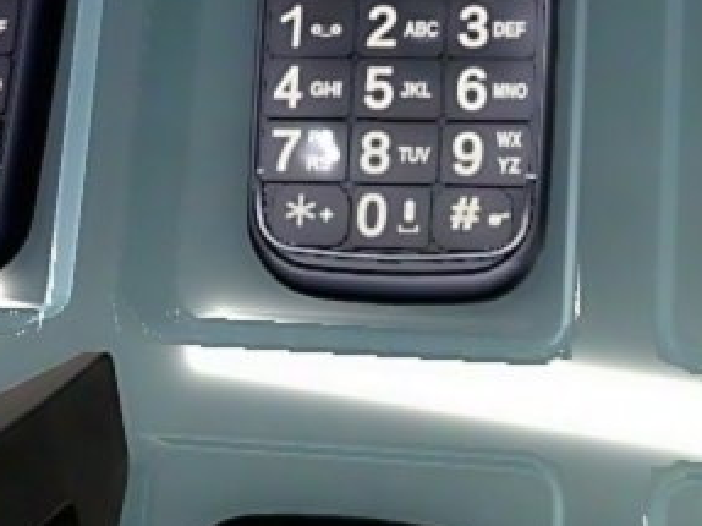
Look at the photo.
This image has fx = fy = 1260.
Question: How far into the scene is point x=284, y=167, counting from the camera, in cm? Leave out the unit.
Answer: 22.0

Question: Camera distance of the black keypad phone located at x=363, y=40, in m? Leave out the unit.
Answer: 0.219

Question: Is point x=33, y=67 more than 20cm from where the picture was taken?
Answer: Yes

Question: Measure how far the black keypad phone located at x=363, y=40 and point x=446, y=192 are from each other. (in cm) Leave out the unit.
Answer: 3.1

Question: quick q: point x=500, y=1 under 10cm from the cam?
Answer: No

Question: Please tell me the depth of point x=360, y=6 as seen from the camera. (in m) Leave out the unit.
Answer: 0.220

